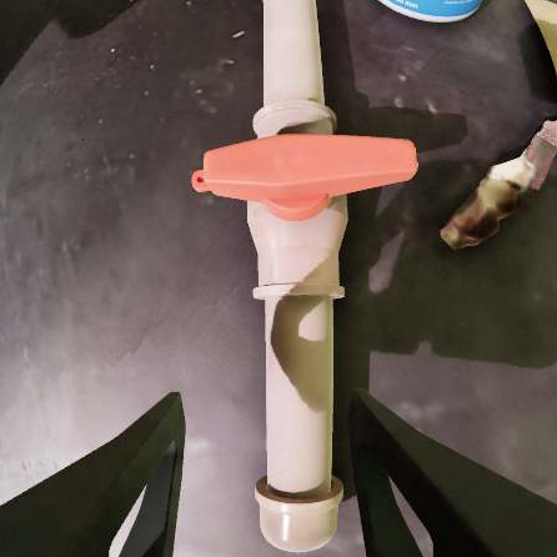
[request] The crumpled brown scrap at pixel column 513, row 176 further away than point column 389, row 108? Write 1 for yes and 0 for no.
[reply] 0
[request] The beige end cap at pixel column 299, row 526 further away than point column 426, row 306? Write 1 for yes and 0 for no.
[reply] 0
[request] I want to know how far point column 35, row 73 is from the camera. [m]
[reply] Around 0.211 m.
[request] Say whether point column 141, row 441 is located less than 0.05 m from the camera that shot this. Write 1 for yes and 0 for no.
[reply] 0
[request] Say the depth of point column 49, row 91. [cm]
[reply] The camera is 20.7 cm from point column 49, row 91.
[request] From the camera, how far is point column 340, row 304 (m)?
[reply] It's 0.174 m away.
